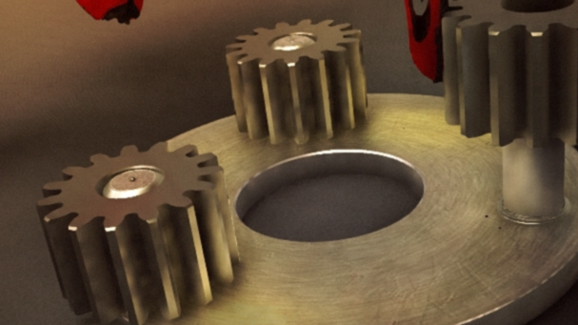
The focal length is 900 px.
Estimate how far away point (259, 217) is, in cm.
25.0
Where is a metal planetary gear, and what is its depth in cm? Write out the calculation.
Position in the image: (126, 247)
Edge pixels: (49, 251), (232, 216)
Size in the image = √((232 − 49)² + (251 − 216)²) = 186 px
Physical size ≈ 4.1 cm
Depth = focal length × physical size / size in the image = 900 × 4.1 / 186 = 19.8 cm
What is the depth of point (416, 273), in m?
0.20
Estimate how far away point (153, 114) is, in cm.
32.8
